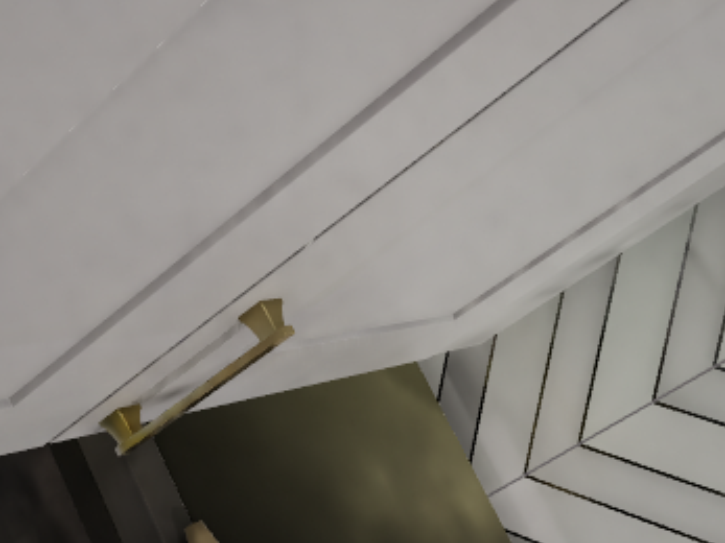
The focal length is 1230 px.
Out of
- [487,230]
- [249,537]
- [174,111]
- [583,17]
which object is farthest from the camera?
[249,537]

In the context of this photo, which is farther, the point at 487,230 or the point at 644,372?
the point at 644,372

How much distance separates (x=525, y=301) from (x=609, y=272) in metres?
0.09

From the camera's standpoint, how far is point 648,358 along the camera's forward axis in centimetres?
111.7

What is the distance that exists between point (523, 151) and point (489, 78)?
0.490 ft

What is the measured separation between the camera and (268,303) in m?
0.69

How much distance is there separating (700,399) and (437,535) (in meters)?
0.26

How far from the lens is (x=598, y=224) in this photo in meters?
0.94

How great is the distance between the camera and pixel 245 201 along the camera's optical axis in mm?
549

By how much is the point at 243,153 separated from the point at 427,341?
56.3 cm

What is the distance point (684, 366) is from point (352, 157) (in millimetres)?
639

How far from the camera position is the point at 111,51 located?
37.1 cm

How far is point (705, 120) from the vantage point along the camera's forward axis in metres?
0.82

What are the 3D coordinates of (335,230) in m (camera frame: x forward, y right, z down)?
(0.636, -0.014, -0.021)

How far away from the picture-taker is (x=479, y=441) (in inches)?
48.05

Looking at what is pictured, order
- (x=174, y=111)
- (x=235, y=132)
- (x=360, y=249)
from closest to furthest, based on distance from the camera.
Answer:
(x=174, y=111) → (x=235, y=132) → (x=360, y=249)

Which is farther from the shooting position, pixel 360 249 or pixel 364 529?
pixel 364 529

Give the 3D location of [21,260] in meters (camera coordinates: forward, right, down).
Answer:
(0.493, -0.134, -0.005)

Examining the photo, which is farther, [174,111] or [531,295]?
[531,295]

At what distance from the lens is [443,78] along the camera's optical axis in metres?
0.51

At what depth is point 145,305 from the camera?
0.60m

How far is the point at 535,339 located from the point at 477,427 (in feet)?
0.36

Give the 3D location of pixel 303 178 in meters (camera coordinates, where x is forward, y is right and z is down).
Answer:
(0.544, -0.026, -0.041)
